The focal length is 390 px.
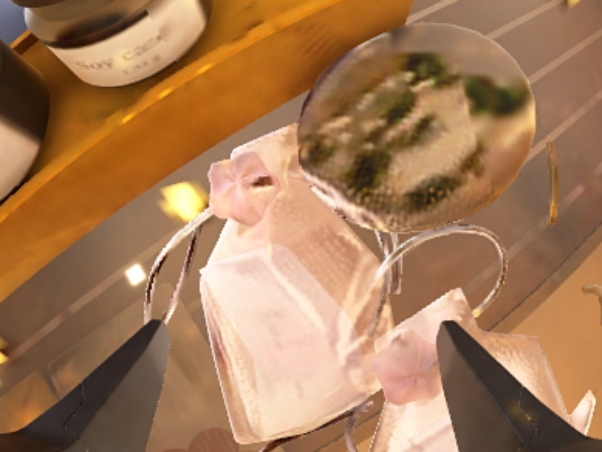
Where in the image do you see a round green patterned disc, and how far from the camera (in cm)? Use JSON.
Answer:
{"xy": [384, 138], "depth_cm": 14.3}

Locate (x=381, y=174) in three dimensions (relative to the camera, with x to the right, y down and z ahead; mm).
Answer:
(30, -19, 143)

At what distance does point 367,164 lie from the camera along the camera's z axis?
0.470ft

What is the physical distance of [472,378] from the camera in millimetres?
88

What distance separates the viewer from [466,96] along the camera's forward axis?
144 millimetres

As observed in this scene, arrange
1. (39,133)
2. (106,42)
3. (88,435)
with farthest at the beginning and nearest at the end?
(39,133) → (106,42) → (88,435)

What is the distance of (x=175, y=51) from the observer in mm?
115

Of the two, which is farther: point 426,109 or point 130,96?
point 426,109

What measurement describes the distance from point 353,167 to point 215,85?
0.194ft

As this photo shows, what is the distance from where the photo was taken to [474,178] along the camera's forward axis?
142 mm

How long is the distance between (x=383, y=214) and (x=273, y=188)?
42 mm

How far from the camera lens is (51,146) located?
0.120 metres

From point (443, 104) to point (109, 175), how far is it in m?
0.135

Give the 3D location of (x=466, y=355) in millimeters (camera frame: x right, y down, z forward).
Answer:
(44, 35, 94)

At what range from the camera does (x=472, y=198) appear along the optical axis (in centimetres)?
14.3

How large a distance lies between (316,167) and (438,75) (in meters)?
0.065

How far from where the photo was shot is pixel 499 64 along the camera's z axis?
0.491ft

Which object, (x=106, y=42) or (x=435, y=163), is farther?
(x=435, y=163)
